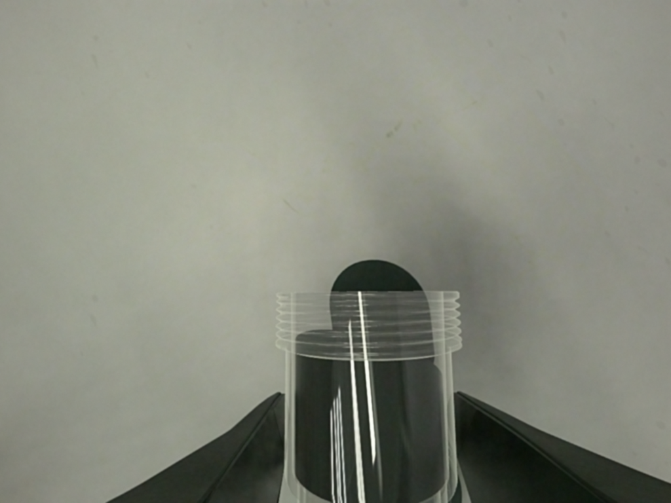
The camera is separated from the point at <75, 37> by 0.187 meters.
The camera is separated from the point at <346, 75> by 0.187 meters.
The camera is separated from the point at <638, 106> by 0.186 meters.
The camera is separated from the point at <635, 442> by 0.186 meters.
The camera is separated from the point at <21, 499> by 0.188 meters.
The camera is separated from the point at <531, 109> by 0.186 meters.
